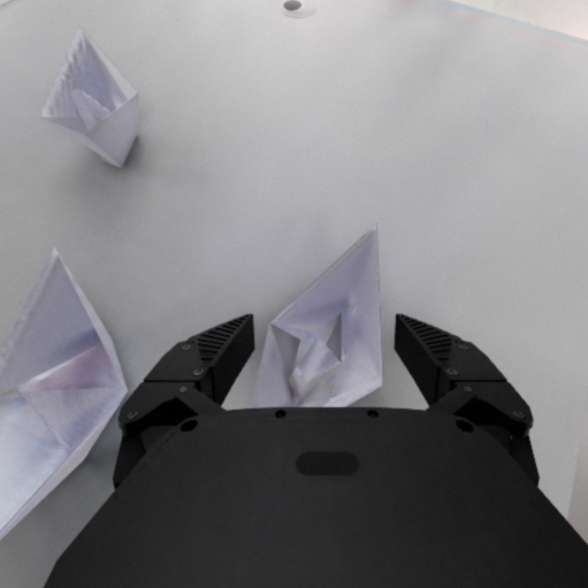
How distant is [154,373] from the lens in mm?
121

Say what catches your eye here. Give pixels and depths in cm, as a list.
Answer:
- pale lavender paper boat [315, 357]: 16.7 cm

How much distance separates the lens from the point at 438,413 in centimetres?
6.4

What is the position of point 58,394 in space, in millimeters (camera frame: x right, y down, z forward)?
(-145, 59, 187)

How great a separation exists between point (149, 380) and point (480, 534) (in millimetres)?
117

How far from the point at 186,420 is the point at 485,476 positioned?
68mm

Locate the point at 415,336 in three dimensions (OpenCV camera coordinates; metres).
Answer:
(0.073, 0.022, 0.136)

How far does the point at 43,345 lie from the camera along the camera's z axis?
0.685ft

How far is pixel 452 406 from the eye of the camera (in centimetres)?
8.4

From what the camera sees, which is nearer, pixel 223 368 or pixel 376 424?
pixel 376 424

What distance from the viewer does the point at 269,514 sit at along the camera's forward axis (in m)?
0.048

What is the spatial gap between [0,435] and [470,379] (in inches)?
11.08

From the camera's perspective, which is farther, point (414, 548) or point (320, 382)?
point (320, 382)

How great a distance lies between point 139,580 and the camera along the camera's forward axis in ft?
0.140

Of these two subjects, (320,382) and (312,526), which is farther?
(320,382)

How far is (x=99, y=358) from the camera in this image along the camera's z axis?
0.219 metres

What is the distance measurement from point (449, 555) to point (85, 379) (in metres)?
0.234

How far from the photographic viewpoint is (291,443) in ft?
0.199
